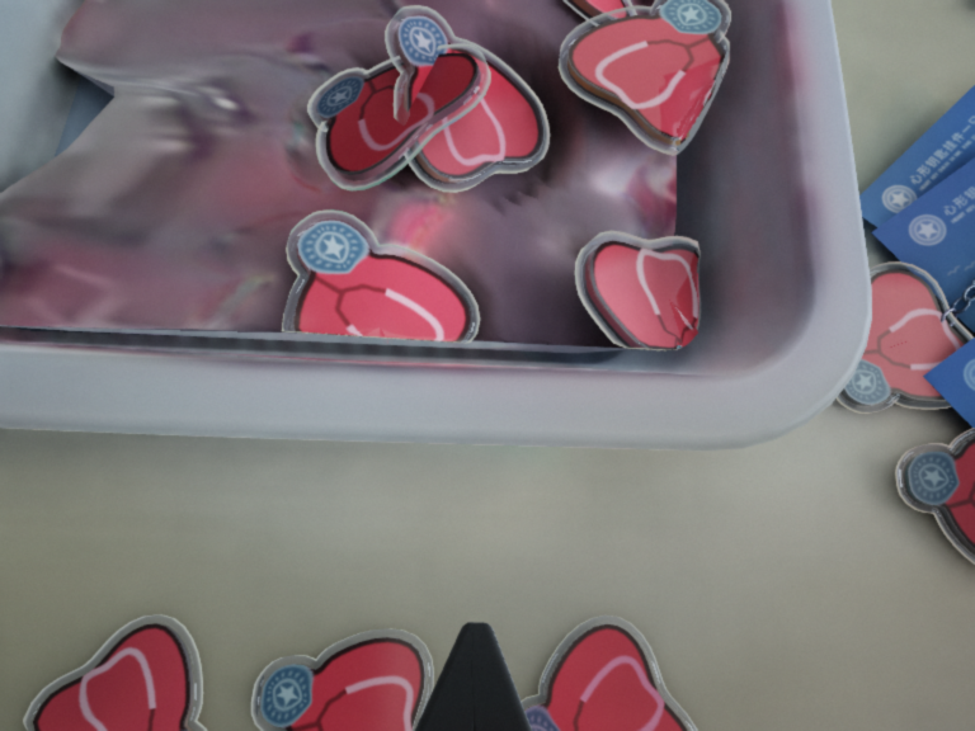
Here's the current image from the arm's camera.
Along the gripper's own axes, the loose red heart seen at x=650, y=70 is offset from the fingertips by 50 millimetres to the right, 88 millimetres up and 135 millimetres forward.
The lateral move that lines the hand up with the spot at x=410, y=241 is 21 millimetres to the left.
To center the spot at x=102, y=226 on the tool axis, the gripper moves 129 millimetres to the left and 39 millimetres up.
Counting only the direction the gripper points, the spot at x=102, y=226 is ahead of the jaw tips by 145 millimetres.
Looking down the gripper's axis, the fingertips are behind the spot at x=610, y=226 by 120 millimetres.
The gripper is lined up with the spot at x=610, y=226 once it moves 39 millimetres to the right and 45 millimetres up.
